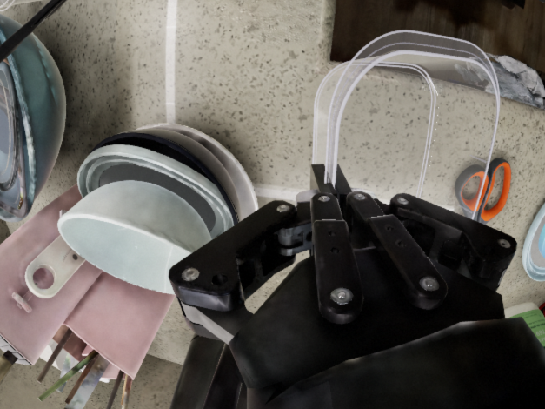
[request] Please give the horizontal and the vertical move that line up the jaws with the blue basin at (43, 111). No need to be exact.
[reply] 25 centimeters to the left, 4 centimeters up.
[request] What is the forward (approach-axis) distance from the jaw tips to the blue basin at (43, 111)? No need to be exact.
[reply] ~7 centimeters.
